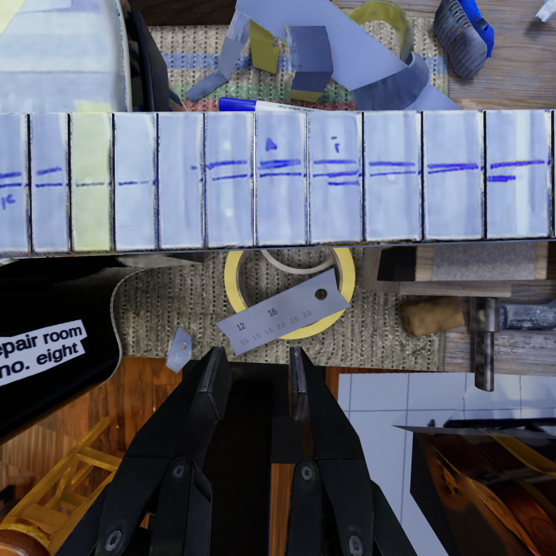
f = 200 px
[request] Please give distance of the small blue-grey hexagonal plate located at (178,355) from the brown sanding block located at (414,317).
A. 20.1 centimeters B. 13.4 centimeters C. 9.0 centimeters D. 6.0 centimeters
[reply] A
[request] Less than 6.7 centimeters between the lens and the blue-grey gauge plate located at (246,327)?
A. Yes B. No
[reply] B
[request] How far does the camera sit from the small blue-grey hexagonal plate located at (178,355)?
A. 17.9 centimeters B. 10.9 centimeters
[reply] A
[request] If I'm looking through this camera, how far away is the brown sanding block located at (414,317)?
A. 10.4 centimeters B. 16.6 centimeters
[reply] B
[request] Please compute the straight-line distance between the yellow masking tape roll located at (235,292) and the blue-grey gauge plate located at (246,327).
A. 0.5 centimeters B. 1.7 centimeters C. 3.0 centimeters D. 0.9 centimeters
[reply] C
[request] Find the distance between the yellow masking tape roll located at (235,292) and the camera.
A. 29.8 centimeters B. 15.6 centimeters
[reply] B
